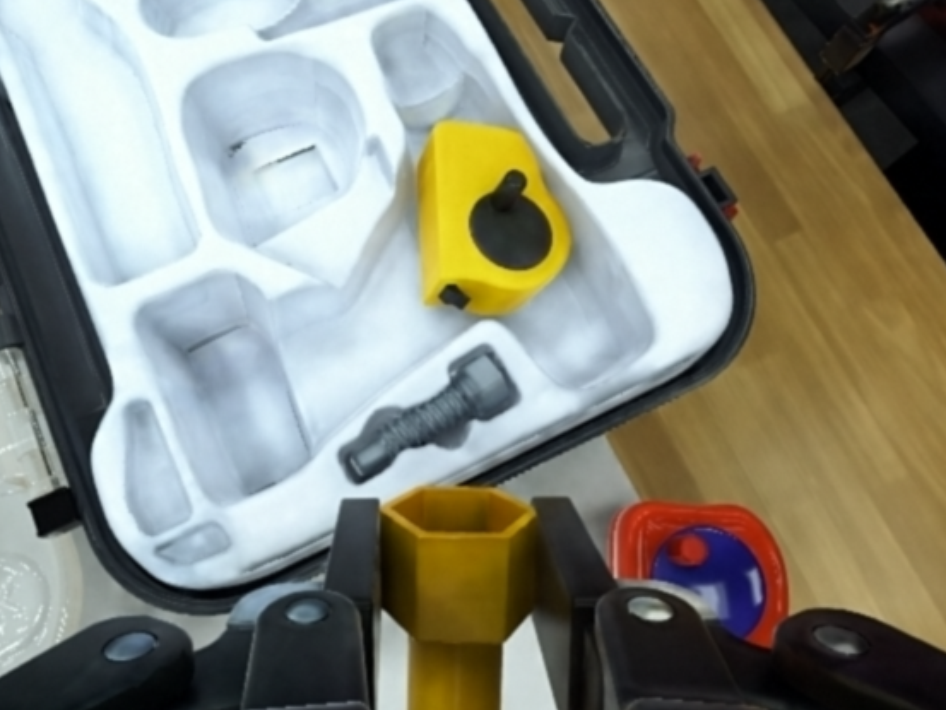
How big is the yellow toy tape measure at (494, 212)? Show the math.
Physical size ≈ 6.8 cm
Edges: (494, 127), (494, 314)
Size in pixels = 314 − 127 = 187 px
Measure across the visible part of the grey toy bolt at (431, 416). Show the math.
Physical size ≈ 5.2 cm
Edges: (355, 468), (499, 372)
Size in pixels = √((499 − 355)² + (468 − 372)²) = 173 px
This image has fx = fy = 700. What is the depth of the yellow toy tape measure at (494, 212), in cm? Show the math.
Distance from the camera = focal length × physical size / size in pixels = 700 × 6.8 / 187 = 25.5 cm
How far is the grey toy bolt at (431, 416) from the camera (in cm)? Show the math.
Distance from the camera = focal length × physical size / size in pixels = 700 × 5.2 / 173 = 21.0 cm
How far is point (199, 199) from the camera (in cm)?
22.9
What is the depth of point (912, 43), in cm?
44.0
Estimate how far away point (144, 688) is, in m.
0.069
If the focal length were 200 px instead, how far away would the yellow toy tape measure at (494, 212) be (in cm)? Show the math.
Distance from the camera = focal length × physical size / size in pixels = 200 × 6.8 / 187 = 7.3 cm
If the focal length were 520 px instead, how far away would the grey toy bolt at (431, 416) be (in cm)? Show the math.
Distance from the camera = focal length × physical size / size in pixels = 520 × 5.2 / 173 = 15.6 cm
